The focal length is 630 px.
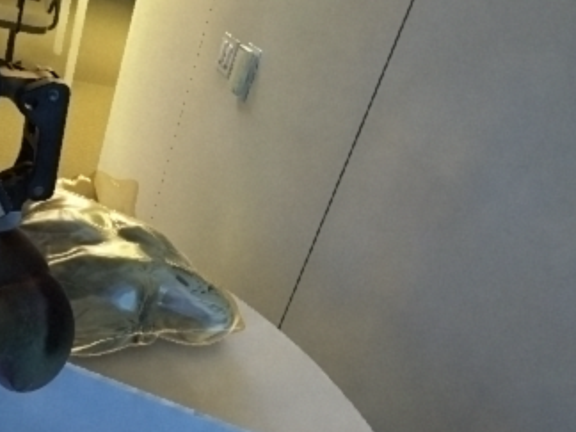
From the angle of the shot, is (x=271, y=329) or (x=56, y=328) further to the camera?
(x=271, y=329)

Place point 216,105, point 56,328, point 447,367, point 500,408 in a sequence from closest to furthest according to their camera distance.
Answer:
point 56,328
point 500,408
point 447,367
point 216,105

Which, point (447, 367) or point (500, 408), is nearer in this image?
point (500, 408)

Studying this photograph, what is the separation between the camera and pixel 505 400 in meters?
0.84

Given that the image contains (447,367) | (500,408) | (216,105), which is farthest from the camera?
(216,105)

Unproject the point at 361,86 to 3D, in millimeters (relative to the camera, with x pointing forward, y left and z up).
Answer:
(1181, -130, 241)

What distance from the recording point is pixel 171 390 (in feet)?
2.00

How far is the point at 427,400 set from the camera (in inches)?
37.79

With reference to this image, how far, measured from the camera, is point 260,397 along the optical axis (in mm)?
652

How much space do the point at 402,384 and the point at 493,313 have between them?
0.21 metres

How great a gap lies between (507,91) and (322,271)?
49.2cm

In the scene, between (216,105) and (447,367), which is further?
(216,105)

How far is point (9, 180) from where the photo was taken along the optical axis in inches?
10.89

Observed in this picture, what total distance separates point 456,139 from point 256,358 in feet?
1.52

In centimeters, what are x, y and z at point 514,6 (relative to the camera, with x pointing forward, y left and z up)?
(89.2, -29.8, 28.4)

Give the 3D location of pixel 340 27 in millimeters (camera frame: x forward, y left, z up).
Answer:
(1266, -100, 377)

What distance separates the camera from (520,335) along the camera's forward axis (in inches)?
32.91

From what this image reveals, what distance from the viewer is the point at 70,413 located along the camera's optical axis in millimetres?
372

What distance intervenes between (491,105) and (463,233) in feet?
0.59

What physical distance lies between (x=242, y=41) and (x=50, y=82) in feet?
4.91

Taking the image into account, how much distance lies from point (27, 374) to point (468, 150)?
77.9 cm

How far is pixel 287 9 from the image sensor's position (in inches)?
58.25

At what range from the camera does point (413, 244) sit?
1.02 metres
